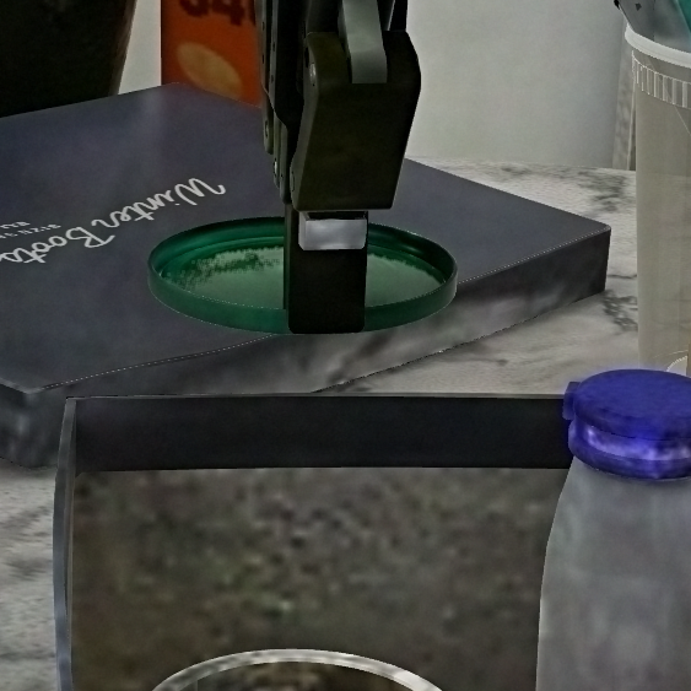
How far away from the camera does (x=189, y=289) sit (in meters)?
0.86

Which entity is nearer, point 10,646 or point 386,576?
point 386,576

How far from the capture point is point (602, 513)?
0.76 metres

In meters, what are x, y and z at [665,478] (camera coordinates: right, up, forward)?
(0.081, -0.033, 0.754)

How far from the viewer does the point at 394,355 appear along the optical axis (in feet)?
3.81

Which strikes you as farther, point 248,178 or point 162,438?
point 248,178

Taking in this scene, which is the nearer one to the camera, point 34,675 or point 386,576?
point 386,576

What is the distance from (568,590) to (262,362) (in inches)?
14.68

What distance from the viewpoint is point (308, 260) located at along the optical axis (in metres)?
0.82

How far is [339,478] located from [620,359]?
14.92 inches

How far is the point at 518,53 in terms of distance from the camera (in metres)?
2.09

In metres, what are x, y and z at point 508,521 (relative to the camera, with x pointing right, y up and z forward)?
(0.045, -0.049, 0.831)

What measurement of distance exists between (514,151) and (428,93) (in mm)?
88

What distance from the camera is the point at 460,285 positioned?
1.19m

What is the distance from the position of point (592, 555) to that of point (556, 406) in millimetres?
76

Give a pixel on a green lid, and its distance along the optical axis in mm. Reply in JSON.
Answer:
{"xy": [244, 279], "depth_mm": 870}

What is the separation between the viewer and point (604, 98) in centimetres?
214.1

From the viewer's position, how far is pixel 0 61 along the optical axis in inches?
58.67
